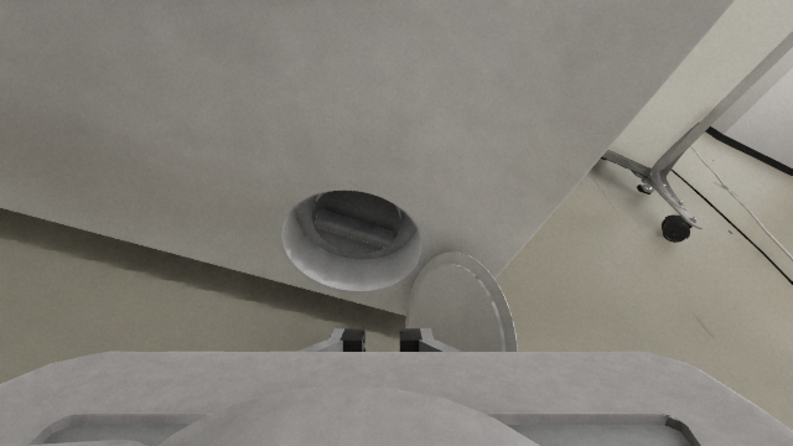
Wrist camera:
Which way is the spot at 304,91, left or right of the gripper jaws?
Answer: left
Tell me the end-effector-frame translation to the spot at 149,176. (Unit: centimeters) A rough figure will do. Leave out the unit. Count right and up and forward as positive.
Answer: -14, +8, +5
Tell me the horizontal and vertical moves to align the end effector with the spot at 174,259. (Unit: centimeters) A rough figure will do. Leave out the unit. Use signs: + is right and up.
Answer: -18, +2
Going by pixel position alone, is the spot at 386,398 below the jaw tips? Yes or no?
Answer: Yes
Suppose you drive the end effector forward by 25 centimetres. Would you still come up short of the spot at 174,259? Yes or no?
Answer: No
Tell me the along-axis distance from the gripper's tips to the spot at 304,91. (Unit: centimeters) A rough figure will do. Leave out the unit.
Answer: 2
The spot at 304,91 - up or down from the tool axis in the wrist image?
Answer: up
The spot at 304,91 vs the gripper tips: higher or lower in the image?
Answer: Higher
